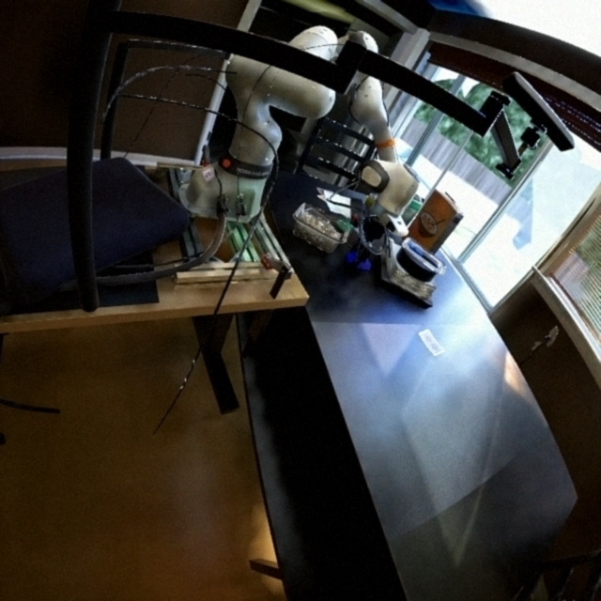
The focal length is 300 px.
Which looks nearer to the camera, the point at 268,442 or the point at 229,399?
the point at 268,442

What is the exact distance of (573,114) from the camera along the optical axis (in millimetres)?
1010

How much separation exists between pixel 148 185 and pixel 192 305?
322 mm

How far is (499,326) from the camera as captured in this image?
1592 mm

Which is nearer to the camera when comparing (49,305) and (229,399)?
(49,305)

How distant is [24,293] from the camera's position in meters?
0.353

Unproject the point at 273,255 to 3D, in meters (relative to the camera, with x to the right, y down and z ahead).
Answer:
(-0.063, -0.105, 0.703)

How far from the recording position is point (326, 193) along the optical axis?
1.277 meters

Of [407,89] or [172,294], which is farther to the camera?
[172,294]

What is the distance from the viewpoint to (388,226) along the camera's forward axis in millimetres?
813

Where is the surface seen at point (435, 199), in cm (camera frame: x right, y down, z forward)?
(56.7, -42.5, 113.6)

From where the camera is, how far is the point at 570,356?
3.799 ft

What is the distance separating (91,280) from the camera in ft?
1.318

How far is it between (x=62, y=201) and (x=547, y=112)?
0.891 metres

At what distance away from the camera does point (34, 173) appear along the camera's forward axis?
594 millimetres

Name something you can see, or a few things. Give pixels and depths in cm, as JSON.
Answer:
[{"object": "black tray", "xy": [383, 282], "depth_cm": 93.1}, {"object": "chair", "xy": [312, 160], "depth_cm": 173.1}]

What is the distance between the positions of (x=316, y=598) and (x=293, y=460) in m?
0.412

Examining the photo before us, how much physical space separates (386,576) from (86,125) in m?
0.889
